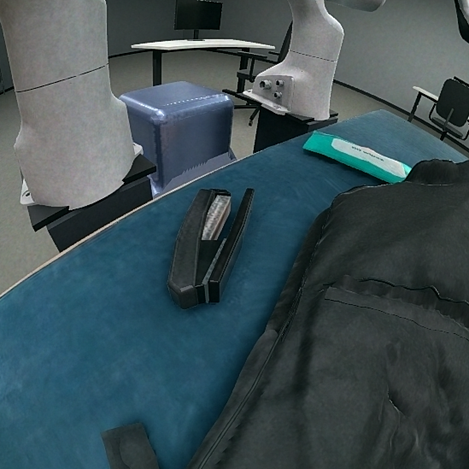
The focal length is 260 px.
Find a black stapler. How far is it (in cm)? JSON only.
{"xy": [196, 285], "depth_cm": 17.6}
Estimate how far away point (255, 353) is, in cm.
14.9
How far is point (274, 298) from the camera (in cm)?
20.9
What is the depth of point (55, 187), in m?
0.22
